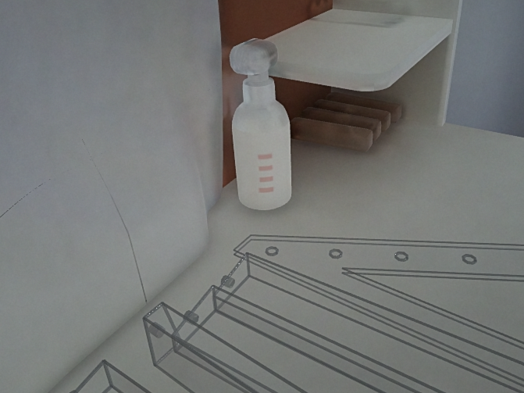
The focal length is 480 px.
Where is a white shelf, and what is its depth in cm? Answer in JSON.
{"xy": [365, 58], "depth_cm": 33.3}
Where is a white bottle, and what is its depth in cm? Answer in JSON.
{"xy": [271, 163], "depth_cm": 33.5}
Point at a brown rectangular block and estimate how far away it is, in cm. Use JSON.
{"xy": [342, 137], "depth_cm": 42.8}
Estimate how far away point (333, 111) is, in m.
0.467
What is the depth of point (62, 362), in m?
0.236
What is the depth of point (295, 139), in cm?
45.4
